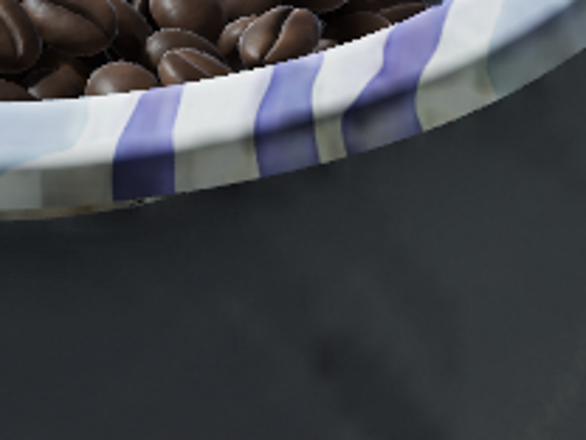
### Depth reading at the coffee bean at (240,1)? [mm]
Roughly 306 mm from the viewpoint.

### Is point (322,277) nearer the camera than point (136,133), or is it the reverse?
Looks like point (136,133).

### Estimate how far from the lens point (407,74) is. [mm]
Around 261 mm.

